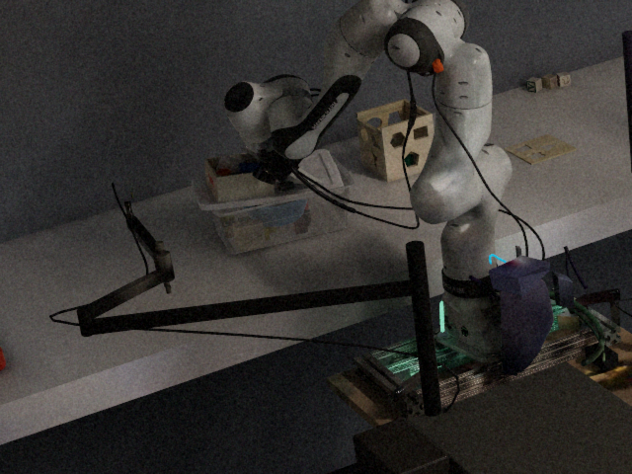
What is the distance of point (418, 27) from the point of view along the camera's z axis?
331.9cm

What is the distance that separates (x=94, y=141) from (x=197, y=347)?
79.3 cm

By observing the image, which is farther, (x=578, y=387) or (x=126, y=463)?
(x=126, y=463)

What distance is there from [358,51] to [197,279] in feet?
2.363

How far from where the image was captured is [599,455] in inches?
121.94

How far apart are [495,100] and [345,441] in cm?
103.7

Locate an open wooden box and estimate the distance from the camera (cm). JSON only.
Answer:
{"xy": [224, 192], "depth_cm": 393.2}

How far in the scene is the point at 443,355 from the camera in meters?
3.622

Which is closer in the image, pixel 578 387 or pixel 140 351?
pixel 578 387

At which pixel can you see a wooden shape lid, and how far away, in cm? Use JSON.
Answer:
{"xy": [563, 148], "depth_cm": 428.2}

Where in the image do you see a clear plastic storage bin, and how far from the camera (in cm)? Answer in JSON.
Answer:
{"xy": [301, 208], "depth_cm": 396.7}

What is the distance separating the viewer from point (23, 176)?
4.164 meters

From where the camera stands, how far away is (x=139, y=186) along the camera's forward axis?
4.307m

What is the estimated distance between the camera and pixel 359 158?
439.4 cm

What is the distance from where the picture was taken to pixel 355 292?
318.9 cm

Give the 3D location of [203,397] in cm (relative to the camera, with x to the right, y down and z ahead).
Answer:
(-29.6, 42.3, 460.0)

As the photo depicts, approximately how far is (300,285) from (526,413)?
717 millimetres

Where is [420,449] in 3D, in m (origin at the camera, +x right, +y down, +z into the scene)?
(0.190, 0.387, 3.175)

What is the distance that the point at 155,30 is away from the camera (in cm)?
418.4

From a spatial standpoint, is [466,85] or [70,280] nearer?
[466,85]
